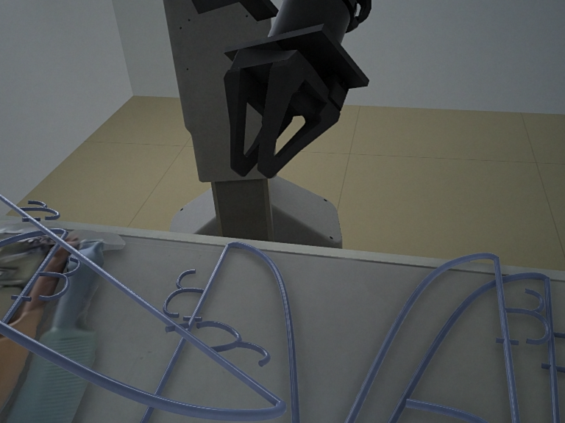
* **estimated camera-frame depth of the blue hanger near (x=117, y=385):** 272 millimeters
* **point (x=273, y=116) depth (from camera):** 406 millimeters
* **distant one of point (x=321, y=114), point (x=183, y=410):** point (x=321, y=114)
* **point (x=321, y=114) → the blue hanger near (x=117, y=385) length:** 247 millimeters
